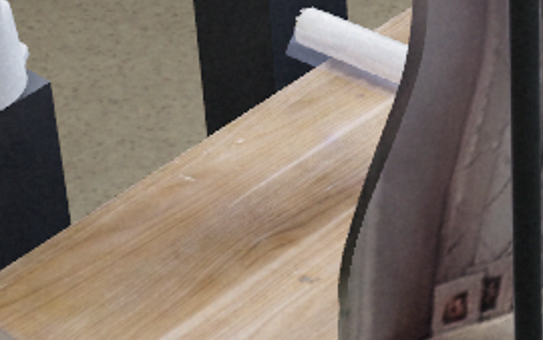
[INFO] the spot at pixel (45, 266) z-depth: 2.81 m.
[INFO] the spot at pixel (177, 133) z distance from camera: 4.50 m.
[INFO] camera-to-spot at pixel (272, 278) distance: 2.77 m.
